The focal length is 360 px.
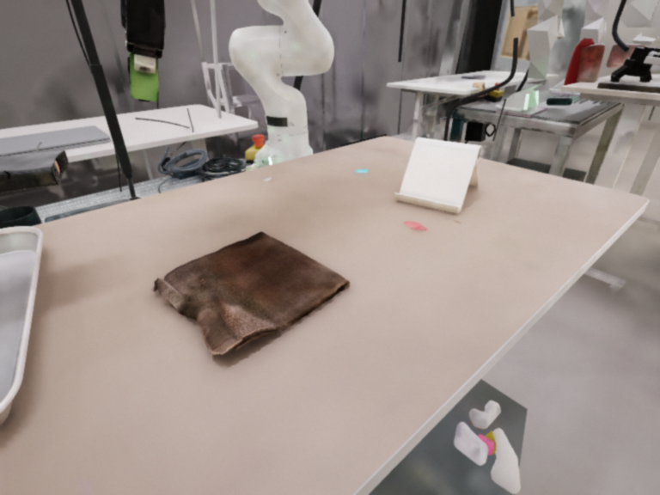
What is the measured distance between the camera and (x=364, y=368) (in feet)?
1.035

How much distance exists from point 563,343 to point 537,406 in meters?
0.388

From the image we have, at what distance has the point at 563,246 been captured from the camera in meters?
0.486

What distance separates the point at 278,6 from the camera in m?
0.801

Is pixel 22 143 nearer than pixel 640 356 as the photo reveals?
Yes

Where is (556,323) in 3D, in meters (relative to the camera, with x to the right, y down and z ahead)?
(1.016, 0.341, 1.628)

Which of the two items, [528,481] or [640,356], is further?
[640,356]

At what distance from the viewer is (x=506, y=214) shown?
57.2cm

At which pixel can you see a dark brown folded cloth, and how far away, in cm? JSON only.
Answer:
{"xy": [250, 289], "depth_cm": 39.8}

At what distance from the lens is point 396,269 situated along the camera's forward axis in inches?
17.51

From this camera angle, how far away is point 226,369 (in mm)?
317

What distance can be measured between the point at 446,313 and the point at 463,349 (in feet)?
0.163

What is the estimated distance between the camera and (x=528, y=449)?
1143 mm

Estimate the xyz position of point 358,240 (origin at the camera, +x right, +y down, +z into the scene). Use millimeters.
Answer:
(40, -10, 508)

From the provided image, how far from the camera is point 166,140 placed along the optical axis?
117.1 centimetres

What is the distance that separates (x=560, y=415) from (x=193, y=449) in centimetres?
139.5

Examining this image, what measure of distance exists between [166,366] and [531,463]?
1226mm

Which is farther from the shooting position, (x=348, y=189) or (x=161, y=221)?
(x=348, y=189)
